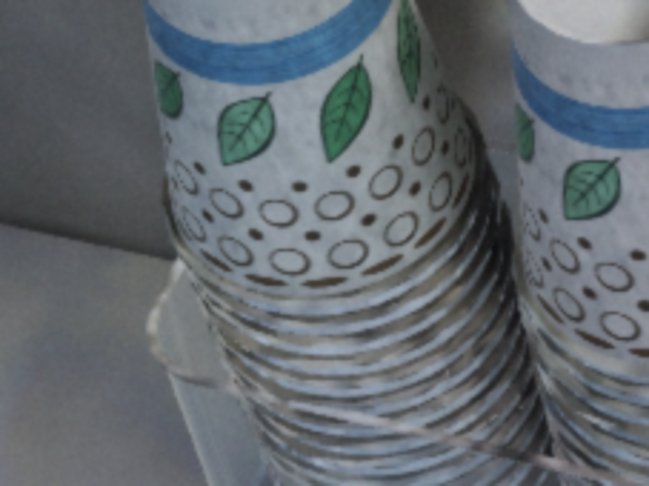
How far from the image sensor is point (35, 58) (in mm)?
1518

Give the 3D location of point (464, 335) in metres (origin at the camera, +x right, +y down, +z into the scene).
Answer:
(0.038, 0.025, 1.383)

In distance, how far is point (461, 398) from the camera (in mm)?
1404

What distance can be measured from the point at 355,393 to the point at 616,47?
18.6 cm

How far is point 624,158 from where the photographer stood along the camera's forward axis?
1.262 metres

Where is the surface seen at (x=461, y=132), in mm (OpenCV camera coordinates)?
(37, -29, 1360)

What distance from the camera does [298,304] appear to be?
1.350m

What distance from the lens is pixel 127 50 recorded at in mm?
1496

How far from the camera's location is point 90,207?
5.150 ft

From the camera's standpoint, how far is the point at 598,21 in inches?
49.12

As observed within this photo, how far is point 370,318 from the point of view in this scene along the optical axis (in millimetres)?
1356

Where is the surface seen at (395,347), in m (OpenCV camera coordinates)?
(0.019, 0.028, 1.371)

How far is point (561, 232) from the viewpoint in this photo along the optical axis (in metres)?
1.295
